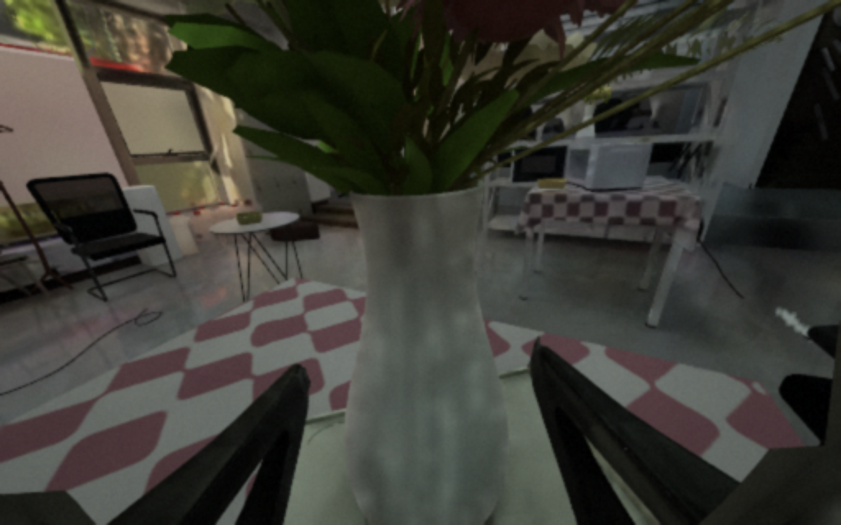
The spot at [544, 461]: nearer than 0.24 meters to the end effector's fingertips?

Yes.

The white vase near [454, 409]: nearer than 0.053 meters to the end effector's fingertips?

Yes.

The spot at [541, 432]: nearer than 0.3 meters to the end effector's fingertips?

Yes.

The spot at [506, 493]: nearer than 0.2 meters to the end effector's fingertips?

Yes.

